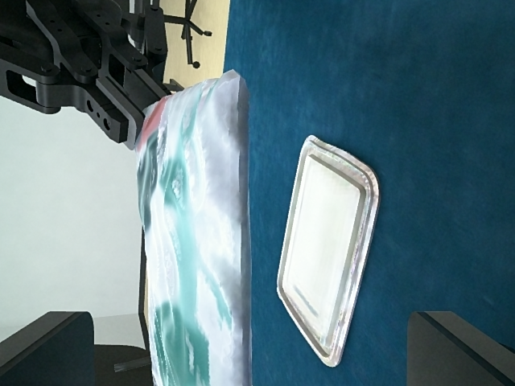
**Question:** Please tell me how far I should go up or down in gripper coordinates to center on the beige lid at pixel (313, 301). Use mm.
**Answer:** Down by 75 millimetres

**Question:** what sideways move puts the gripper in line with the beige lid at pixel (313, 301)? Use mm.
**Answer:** Right by 50 millimetres

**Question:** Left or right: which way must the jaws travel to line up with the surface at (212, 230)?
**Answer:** Left

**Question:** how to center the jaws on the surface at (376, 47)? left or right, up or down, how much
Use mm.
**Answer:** Right by 85 millimetres; up by 126 millimetres

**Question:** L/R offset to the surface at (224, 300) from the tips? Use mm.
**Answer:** Left by 9 millimetres

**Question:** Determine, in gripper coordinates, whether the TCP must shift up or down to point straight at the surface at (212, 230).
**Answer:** Up

